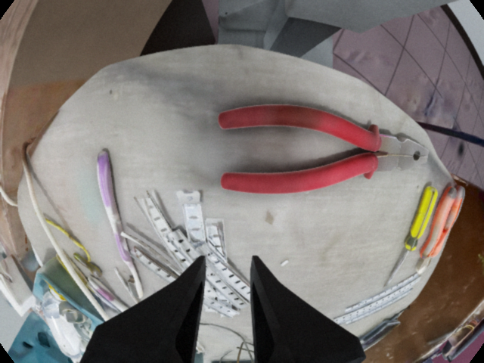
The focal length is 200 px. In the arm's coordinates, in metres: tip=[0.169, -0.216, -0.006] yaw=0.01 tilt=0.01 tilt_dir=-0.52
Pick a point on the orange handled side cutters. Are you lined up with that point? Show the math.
Orange handled side cutters: pixel (434, 243)
Going straight down, the gripper lands at: (231, 207)
Gap right in the image ≈ 0.292 m
Gap up in the image ≈ -0.048 m
Image right, in the arm's axes = (cos(yaw), sin(yaw)) = (cos(0.01), sin(0.01)) = (1.000, 0.010)
Image up, in the arm's axes = (-sin(yaw), cos(yaw)) = (-0.010, 1.000)
Move = gap right * image right + gap up * image up = 0.292 * (1.000, 0.010) + (-0.048) * (-0.010, 1.000) = (0.292, -0.045) m
Target = tip + move = (0.169, -0.216) + (0.292, -0.045) = (0.461, -0.261) m
Length of the move = sqrt(0.292^2 + (-0.045)^2) = 0.295 m
Lined up (within 0.02 m)? 0.295 >= 0.02, so no
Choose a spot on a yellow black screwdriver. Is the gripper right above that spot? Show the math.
Yellow black screwdriver: pixel (420, 221)
Going straight down, the gripper lands at: (231, 207)
Gap right in the image ≈ 0.227 m
Gap up in the image ≈ -0.008 m
Image right, in the arm's axes = (cos(yaw), sin(yaw)) = (cos(0.01), sin(0.01)) = (1.000, 0.010)
Image up, in the arm's axes = (-sin(yaw), cos(yaw)) = (-0.010, 1.000)
Move = gap right * image right + gap up * image up = 0.227 * (1.000, 0.010) + (-0.008) * (-0.010, 1.000) = (0.227, -0.006) m
Target = tip + move = (0.169, -0.216) + (0.227, -0.006) = (0.396, -0.222) m
Length of the move = sqrt(0.227^2 + (-0.006)^2) = 0.227 m
Lined up (within 0.02 m)? 0.227 >= 0.02, so no
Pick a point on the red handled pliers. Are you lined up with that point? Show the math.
Red handled pliers: pixel (402, 154)
Going straight down, the gripper lands at: (231, 207)
Gap right in the image ≈ 0.154 m
Gap up in the image ≈ 0.065 m
Image right, in the arm's axes = (cos(yaw), sin(yaw)) = (cos(0.01), sin(0.01)) = (1.000, 0.010)
Image up, in the arm's axes = (-sin(yaw), cos(yaw)) = (-0.010, 1.000)
Move = gap right * image right + gap up * image up = 0.154 * (1.000, 0.010) + 0.065 * (-0.010, 1.000) = (0.153, 0.067) m
Target = tip + move = (0.169, -0.216) + (0.153, 0.067) = (0.322, -0.149) m
Length of the move = sqrt(0.153^2 + 0.067^2) = 0.167 m
Lined up (within 0.02 m)? 0.167 >= 0.02, so no
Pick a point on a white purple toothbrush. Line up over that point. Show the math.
White purple toothbrush: pixel (134, 282)
Going straight down, the gripper lands at: (231, 207)
Gap right in the image ≈ -0.112 m
Gap up in the image ≈ -0.106 m
Image right, in the arm's axes = (cos(yaw), sin(yaw)) = (cos(0.01), sin(0.01)) = (1.000, 0.010)
Image up, in the arm's axes = (-sin(yaw), cos(yaw)) = (-0.010, 1.000)
Move = gap right * image right + gap up * image up = -0.112 * (1.000, 0.010) + (-0.106) * (-0.010, 1.000) = (-0.111, -0.107) m
Target = tip + move = (0.169, -0.216) + (-0.111, -0.107) = (0.058, -0.323) m
Length of the move = sqrt((-0.111)^2 + (-0.107)^2) = 0.154 m
Lined up before moving (within 0.02 m)? 0.154 >= 0.02, so no
